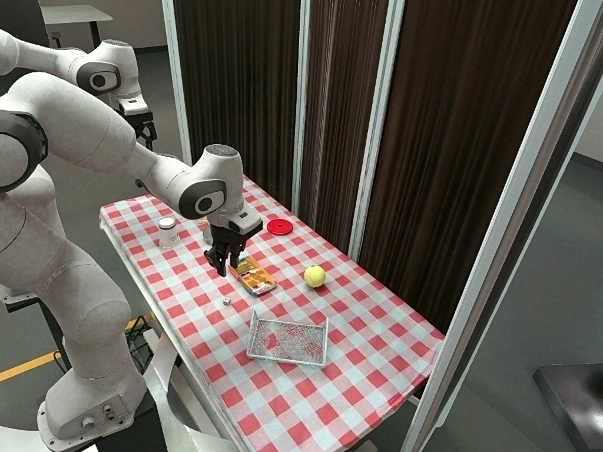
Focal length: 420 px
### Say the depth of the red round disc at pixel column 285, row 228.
60.5 inches.

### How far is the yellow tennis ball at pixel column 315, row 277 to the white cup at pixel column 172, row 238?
Straight line: 20.0 inches.

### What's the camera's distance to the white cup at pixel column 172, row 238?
55.8 inches from the camera.

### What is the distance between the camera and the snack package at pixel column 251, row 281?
50.8 inches from the camera.

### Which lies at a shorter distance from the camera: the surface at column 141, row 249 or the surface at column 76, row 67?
the surface at column 76, row 67

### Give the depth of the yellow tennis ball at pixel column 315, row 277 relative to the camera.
The camera is 50.2 inches from the yellow tennis ball at pixel column 315, row 277.

